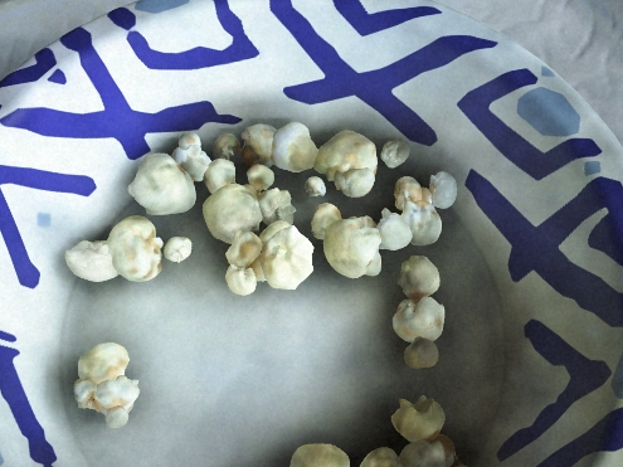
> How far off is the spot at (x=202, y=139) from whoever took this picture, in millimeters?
186
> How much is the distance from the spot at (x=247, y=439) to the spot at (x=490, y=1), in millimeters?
144
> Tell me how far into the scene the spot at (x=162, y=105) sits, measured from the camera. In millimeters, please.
177
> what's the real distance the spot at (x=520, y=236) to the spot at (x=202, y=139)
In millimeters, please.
80
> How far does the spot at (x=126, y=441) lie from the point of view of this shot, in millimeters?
156
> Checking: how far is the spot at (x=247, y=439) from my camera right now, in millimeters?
155
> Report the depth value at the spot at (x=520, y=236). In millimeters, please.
161
